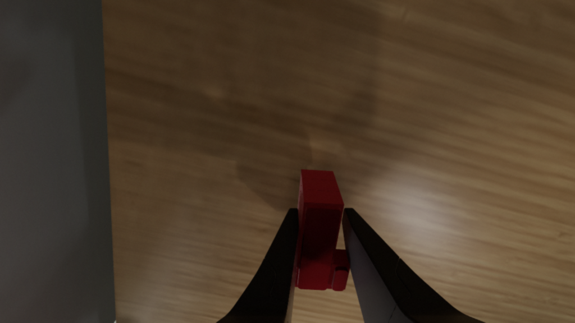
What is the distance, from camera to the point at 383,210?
0.501 ft

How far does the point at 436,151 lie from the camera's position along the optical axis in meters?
0.136

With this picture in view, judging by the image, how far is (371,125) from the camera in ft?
0.427

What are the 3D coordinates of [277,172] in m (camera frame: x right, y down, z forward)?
(-0.006, 0.006, 0.142)

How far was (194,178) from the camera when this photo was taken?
143mm

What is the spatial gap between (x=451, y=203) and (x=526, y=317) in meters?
0.139

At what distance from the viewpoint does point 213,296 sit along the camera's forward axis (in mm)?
186

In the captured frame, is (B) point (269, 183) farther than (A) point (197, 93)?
Yes

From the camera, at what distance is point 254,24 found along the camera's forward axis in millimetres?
111

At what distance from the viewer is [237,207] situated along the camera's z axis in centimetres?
15.2

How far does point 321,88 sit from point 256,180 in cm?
6.2

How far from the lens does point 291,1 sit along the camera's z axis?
0.107m

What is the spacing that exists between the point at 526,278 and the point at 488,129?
129mm

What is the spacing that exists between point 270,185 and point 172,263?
0.305 ft

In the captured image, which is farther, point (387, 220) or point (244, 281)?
point (244, 281)

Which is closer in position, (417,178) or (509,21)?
(509,21)

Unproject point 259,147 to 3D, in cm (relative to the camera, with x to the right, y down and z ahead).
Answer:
(-1.5, -0.8, 13.5)
